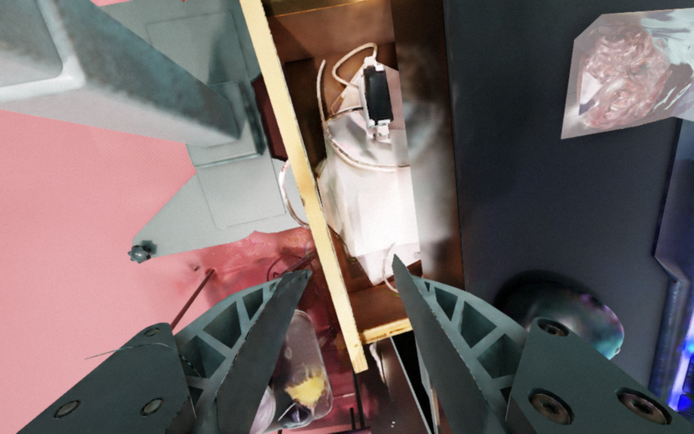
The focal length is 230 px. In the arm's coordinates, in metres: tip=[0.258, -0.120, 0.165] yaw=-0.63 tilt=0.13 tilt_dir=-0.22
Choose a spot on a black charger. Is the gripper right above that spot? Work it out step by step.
Black charger: at (377, 88)
Spot straight below the gripper: (333, 208)
Error right in the picture ≈ 0.053 m
Error up in the picture ≈ 0.138 m
Picture right, in the arm's axes = (cos(yaw), sin(yaw)) = (cos(-0.63), sin(-0.63)) = (0.808, -0.589)
Picture up, in the arm's axes = (-sin(yaw), cos(yaw)) = (0.589, 0.808)
Move = error right × picture right + error up × picture up = 0.053 × (0.808, -0.589) + 0.138 × (0.589, 0.808) = (0.124, 0.080) m
New position = tip + move = (0.258, -0.120) + (0.124, 0.080) = (0.382, -0.040) m
Distance to move = √(0.124² + 0.080²) = 0.148 m
Lined up (within 0.02 m)? 0.148 ≥ 0.02, so no
